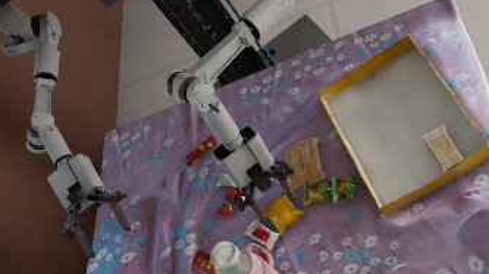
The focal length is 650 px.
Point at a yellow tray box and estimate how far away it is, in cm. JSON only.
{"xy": [417, 97], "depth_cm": 129.2}
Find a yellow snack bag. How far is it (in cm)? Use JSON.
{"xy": [284, 216], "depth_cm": 127.0}
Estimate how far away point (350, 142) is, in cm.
131.4
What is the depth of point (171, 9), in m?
1.722
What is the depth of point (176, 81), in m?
1.087
